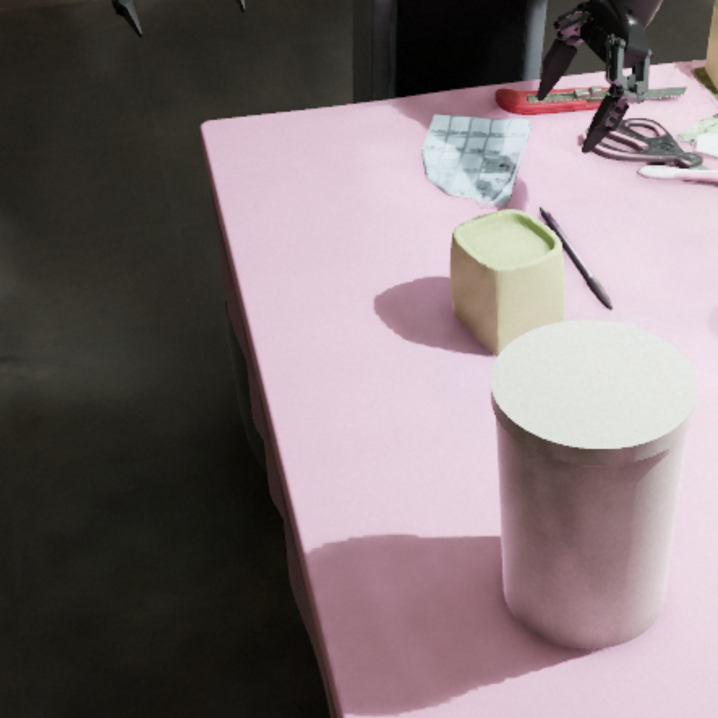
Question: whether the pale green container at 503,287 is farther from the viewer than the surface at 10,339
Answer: No.

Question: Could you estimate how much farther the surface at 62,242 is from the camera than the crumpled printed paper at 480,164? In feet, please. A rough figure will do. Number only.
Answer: 4

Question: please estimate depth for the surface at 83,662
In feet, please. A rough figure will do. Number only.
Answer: 7

